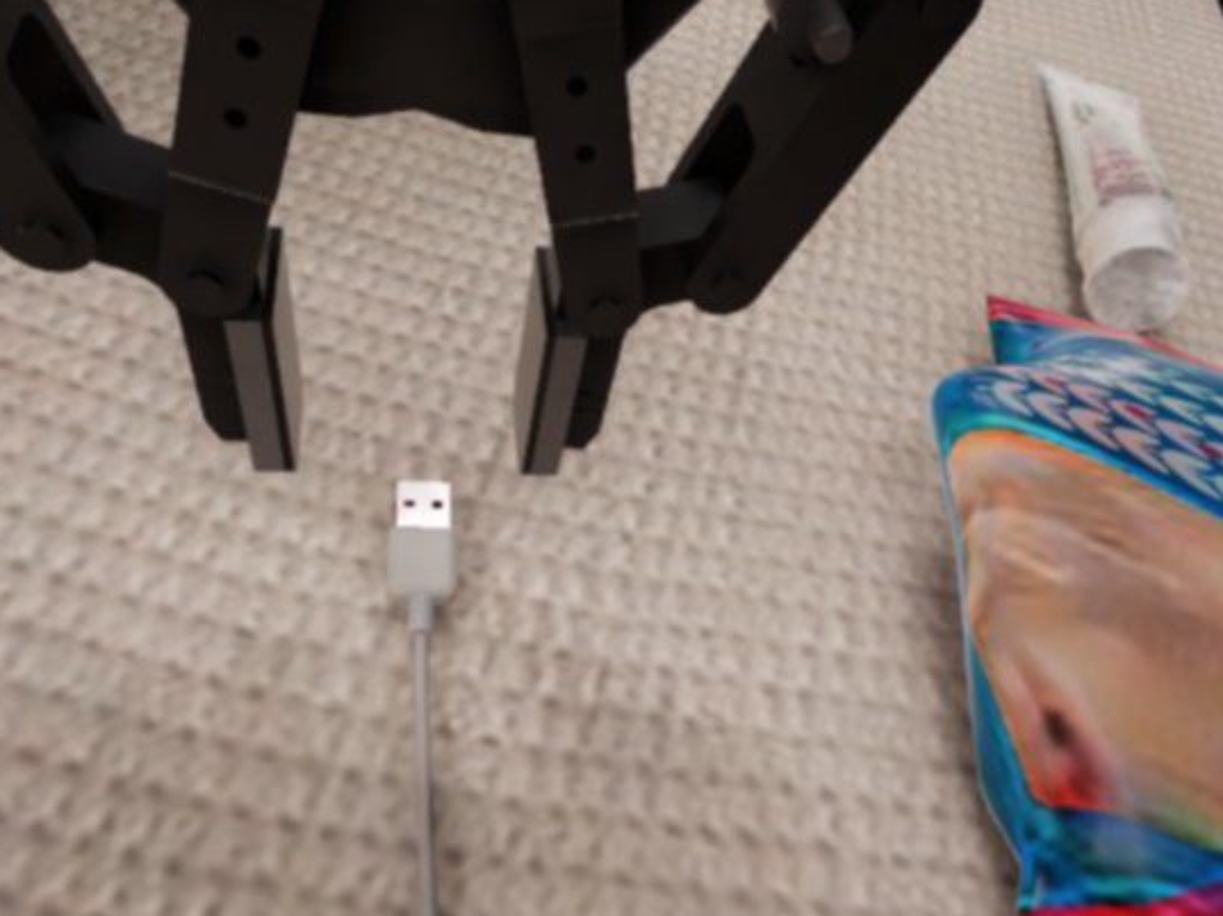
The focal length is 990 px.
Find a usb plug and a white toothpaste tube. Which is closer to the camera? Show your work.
Usb plug: at (417, 568), depth ~ 20.8 cm
White toothpaste tube: at (1092, 135), depth ~ 36.6 cm
Depths: 20.8 < 36.6
Answer: usb plug
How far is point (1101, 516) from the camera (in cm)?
20.2
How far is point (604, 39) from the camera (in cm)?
11.3
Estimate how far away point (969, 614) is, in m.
0.203
